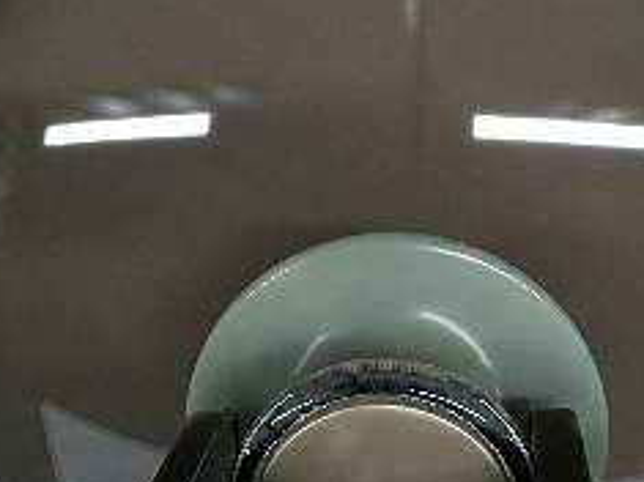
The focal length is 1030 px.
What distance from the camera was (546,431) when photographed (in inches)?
5.88

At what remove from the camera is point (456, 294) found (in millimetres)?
163

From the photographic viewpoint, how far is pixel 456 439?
0.14 metres

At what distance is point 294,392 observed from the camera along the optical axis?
146 millimetres

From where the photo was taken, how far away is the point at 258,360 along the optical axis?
17.0 cm
